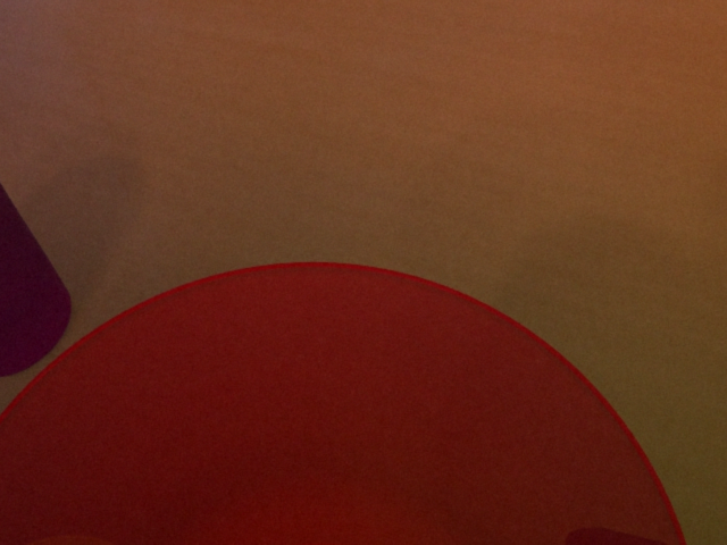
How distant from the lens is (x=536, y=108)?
1.244 feet

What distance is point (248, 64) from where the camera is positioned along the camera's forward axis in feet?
1.53

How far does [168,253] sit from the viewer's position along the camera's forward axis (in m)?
0.39

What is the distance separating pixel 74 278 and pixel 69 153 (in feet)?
0.33

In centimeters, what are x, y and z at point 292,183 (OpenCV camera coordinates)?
(-3.4, -4.3, 39.3)

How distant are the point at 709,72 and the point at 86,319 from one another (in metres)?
0.30

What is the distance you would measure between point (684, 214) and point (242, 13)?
0.30 metres

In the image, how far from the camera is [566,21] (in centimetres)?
41.2

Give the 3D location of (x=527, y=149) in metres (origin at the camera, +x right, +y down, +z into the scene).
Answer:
(0.072, -0.054, 0.365)

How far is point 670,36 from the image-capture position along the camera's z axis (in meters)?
0.38

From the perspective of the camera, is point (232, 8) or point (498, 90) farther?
point (232, 8)

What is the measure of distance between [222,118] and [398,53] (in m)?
0.10

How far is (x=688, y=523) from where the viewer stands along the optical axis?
0.823 ft

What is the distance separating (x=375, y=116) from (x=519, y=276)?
12.7 cm

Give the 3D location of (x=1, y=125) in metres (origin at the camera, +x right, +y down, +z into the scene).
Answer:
(-0.222, -0.090, 0.498)

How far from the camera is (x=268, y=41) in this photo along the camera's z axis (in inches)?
18.66

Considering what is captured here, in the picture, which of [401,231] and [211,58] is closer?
[401,231]

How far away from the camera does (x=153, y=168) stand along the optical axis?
43.0cm

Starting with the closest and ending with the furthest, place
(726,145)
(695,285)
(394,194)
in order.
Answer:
(695,285) < (726,145) < (394,194)

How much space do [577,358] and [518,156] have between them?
0.11 meters

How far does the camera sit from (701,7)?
1.282 ft

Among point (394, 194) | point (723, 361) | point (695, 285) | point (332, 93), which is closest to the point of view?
point (723, 361)

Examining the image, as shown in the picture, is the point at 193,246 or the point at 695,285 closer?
the point at 695,285
